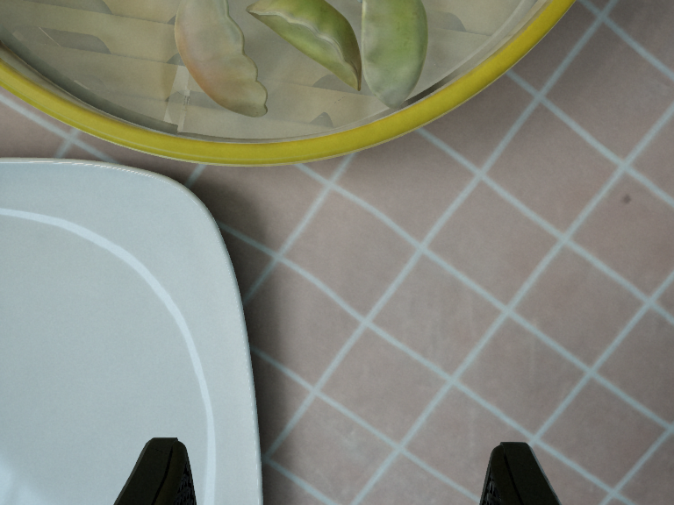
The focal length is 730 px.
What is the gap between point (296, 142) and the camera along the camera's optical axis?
0.23m

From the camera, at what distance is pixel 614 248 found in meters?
0.31

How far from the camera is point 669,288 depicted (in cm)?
31.8

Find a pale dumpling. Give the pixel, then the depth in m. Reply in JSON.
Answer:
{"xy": [196, 37], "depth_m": 0.237}

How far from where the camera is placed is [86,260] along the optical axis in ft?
0.97

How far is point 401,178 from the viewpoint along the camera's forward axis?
0.30m

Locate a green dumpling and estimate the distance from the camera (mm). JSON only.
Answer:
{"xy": [303, 17], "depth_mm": 236}

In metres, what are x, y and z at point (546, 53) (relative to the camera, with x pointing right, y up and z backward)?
(0.084, 0.080, -0.293)

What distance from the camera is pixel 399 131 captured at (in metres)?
0.23

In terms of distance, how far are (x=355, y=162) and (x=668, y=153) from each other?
130 mm

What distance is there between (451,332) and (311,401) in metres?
0.07

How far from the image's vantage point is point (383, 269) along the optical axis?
12.20 inches

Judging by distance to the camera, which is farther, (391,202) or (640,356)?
(640,356)

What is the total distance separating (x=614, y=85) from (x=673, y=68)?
0.080ft

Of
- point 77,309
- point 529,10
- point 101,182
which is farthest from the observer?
point 77,309

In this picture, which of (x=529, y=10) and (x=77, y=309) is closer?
(x=529, y=10)

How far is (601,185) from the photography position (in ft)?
1.01

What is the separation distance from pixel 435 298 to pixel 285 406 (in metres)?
0.08

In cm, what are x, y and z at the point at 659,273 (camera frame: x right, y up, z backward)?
(13.9, -0.9, -31.6)

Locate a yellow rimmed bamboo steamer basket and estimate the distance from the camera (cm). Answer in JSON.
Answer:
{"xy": [445, 103], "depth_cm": 22.6}
